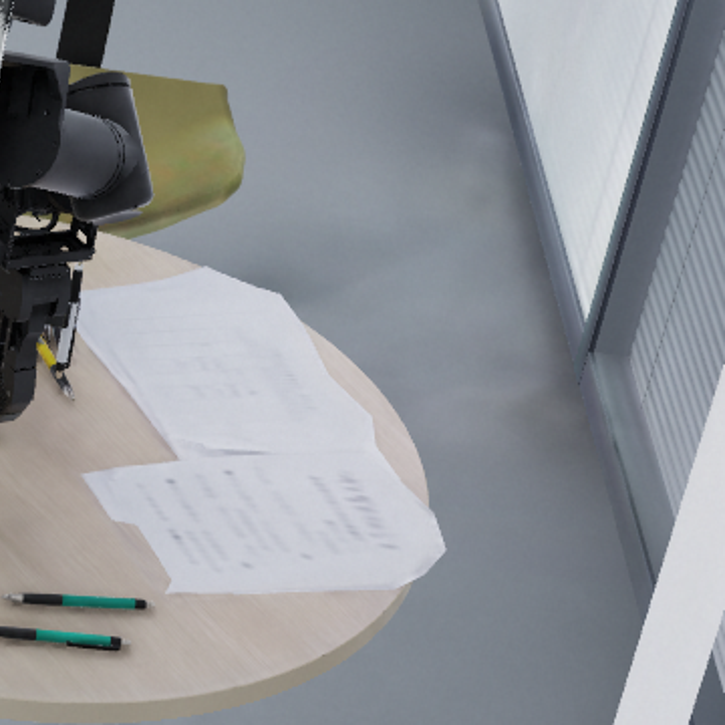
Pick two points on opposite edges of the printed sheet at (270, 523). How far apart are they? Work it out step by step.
True size ≈ 30.7 cm
Edges: (139, 526), (436, 521)
Apparent size = √((436 - 139)² + (526 - 521)²) = 297 px
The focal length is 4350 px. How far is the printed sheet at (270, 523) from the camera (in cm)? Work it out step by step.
Distance = focal length · true size / apparent size = 4350 · 30.7 / 297 = 449.6 cm
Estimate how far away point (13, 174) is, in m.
3.82
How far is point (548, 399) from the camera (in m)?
5.99
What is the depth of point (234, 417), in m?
4.40
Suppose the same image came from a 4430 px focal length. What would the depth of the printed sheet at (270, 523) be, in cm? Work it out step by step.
Distance = focal length · true size / apparent size = 4430 · 30.7 / 297 = 457.9 cm
